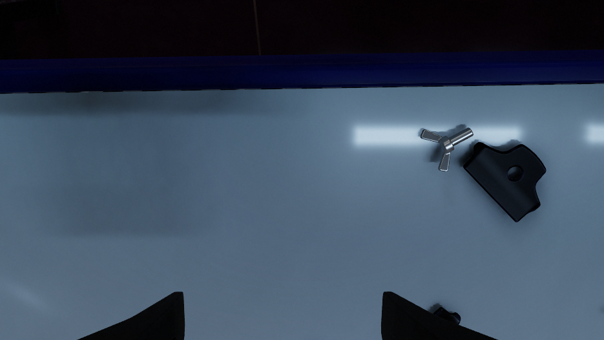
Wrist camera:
Is the gripper lined up with the silver wing screw at (444, 166) to within 4.1cm? (Y/N)
=> N.
What forward advance puts the fingertips level with the black plate at (532, 169) in cm? A rough figure will do.
=> 12
Need to know: does aligning with the black plate at (532, 169) require a leftward move of the jaws? (Y/N)
=> N.
L/R offset to pixel (354, 292) from the tips in cm? A rough figure will do.
=> right 4
How far across, left or right, is pixel (114, 180) from the jaws in cm? A rough figure will do.
=> left 9
